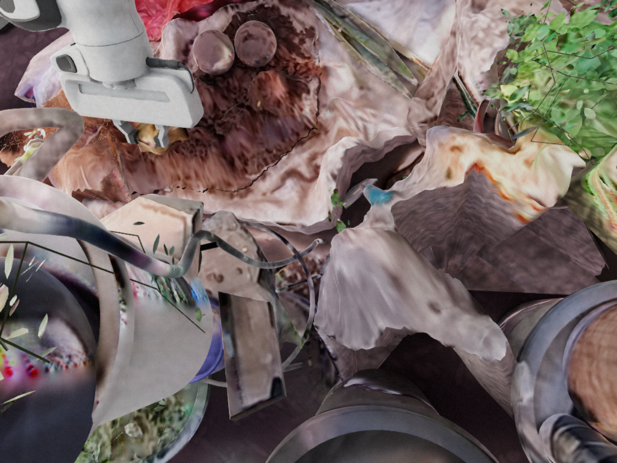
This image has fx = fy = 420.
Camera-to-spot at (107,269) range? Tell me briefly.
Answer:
It's roughly 8 inches from the lens.
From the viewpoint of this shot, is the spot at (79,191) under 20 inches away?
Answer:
no
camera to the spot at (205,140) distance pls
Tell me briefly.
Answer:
28 inches or so.
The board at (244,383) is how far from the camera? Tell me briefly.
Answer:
Maybe 14 inches.
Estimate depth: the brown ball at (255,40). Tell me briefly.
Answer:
The camera is 26 inches from the brown ball at (255,40).
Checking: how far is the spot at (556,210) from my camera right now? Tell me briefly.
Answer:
Estimated at 22 inches.
